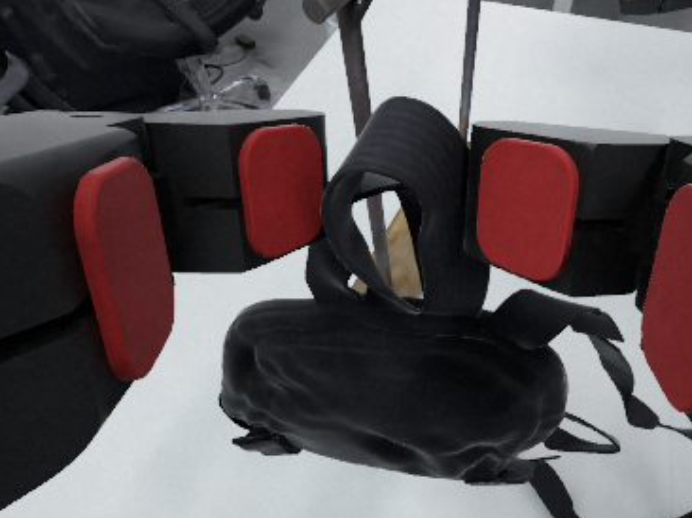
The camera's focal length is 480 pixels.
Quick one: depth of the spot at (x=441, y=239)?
15.6 centimeters
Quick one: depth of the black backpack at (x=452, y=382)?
22.2 centimeters
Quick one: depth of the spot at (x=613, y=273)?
10.9 centimeters
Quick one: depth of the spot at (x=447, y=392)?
22.6 centimeters
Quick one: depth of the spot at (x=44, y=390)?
7.0 centimeters
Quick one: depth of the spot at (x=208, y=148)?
12.2 centimeters
